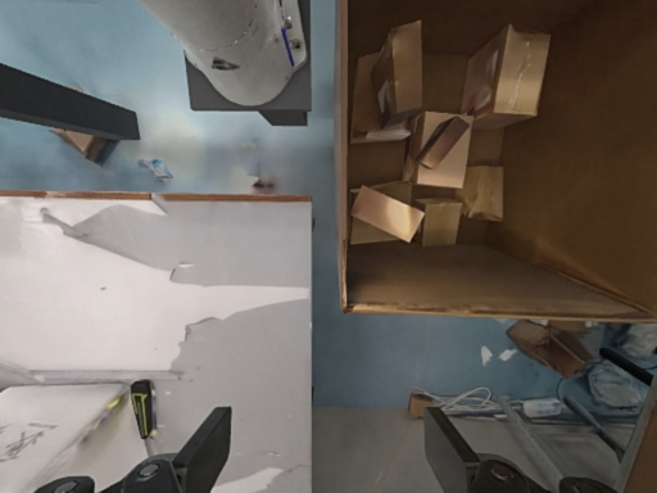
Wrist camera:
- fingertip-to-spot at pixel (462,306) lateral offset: 24.7 centimeters right
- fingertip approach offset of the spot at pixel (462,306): 33.9 centimeters
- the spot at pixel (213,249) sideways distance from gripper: 22.0 centimeters left
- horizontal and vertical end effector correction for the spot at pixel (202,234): 23.8 centimeters left; 14.6 centimeters up
